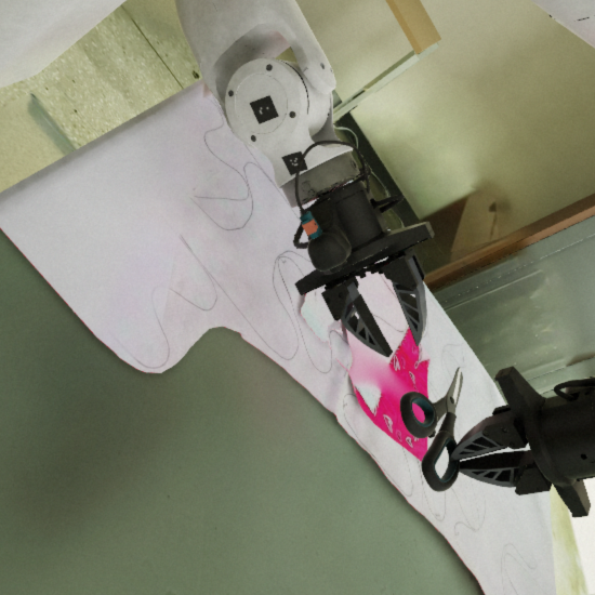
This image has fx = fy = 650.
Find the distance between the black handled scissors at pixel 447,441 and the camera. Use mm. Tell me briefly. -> Approximately 623 mm.
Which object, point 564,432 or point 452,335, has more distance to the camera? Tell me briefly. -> Point 452,335.
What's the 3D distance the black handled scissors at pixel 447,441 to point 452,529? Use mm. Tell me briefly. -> 342 mm or so.
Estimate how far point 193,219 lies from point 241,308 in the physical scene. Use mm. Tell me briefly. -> Around 113 mm, point to point.
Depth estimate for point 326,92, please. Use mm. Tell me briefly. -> Close to 603 mm.
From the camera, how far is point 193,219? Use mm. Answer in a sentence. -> Point 193,219 sits about 720 mm away.
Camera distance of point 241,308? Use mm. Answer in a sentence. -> Point 241,308 sits about 725 mm away.
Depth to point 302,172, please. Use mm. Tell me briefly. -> Estimated at 594 mm.
